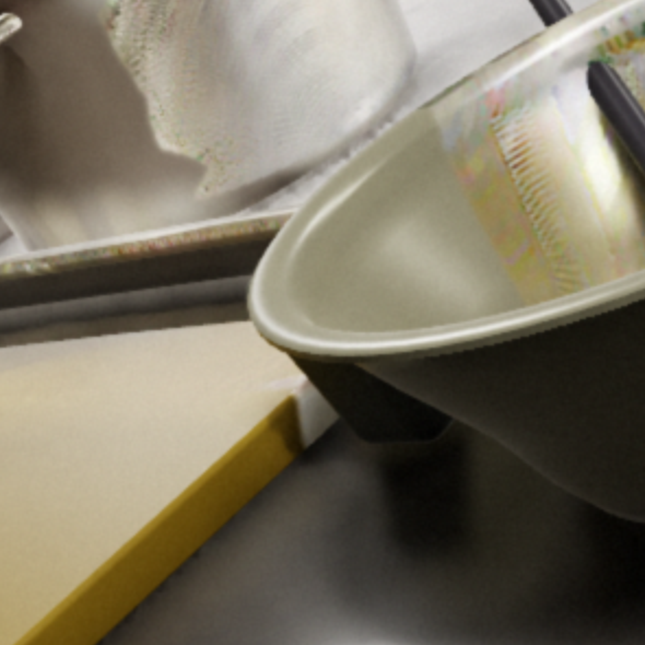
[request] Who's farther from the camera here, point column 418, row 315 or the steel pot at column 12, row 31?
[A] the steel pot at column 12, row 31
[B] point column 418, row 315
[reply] [A]
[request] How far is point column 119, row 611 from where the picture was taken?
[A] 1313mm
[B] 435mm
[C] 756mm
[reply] [B]
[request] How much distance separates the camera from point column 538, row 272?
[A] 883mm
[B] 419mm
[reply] [B]
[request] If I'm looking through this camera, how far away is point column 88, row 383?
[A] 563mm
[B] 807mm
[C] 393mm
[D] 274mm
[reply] [A]
